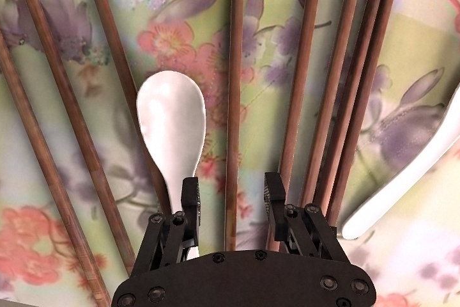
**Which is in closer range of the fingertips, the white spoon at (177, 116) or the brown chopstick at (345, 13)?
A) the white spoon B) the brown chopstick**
A)

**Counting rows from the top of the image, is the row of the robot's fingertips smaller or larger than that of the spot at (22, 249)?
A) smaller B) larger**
A)

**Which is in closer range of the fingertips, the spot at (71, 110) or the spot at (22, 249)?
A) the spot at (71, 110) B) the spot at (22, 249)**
A)

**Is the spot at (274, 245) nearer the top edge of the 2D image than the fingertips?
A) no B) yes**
A)

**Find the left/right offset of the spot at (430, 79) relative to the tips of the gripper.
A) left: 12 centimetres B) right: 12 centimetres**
B)

